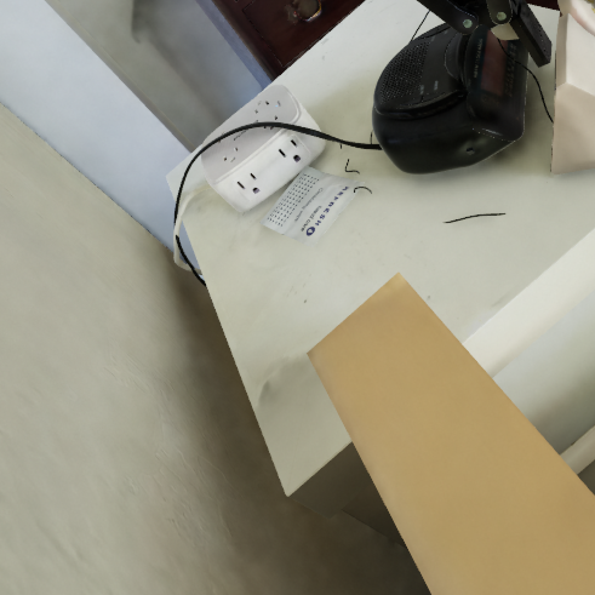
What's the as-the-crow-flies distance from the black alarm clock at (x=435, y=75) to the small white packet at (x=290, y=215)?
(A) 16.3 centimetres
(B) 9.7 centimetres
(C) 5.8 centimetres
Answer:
(A) 16.3 centimetres
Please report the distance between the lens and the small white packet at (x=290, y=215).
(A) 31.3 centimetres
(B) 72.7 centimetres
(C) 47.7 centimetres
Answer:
(C) 47.7 centimetres
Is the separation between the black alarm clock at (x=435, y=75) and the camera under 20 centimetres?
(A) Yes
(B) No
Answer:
(B) No
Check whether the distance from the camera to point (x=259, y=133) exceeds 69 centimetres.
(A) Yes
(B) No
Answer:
(B) No
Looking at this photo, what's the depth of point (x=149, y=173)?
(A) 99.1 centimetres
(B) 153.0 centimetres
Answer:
(B) 153.0 centimetres
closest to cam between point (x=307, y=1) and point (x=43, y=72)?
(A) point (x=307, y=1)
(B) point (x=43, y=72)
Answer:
(A) point (x=307, y=1)
